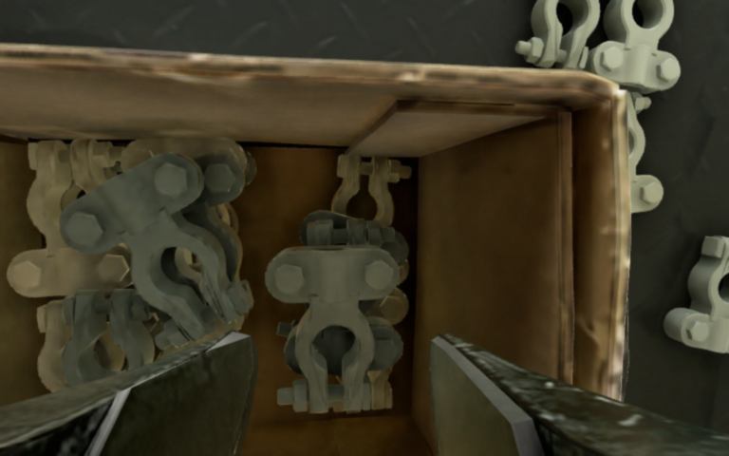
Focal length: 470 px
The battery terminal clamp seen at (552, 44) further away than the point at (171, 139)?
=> Yes.
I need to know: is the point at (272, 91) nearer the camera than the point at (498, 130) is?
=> Yes.
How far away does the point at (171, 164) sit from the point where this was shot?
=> 0.148 m.
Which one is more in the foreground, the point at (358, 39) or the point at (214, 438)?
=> The point at (214, 438).
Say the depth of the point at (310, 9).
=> 0.222 m.
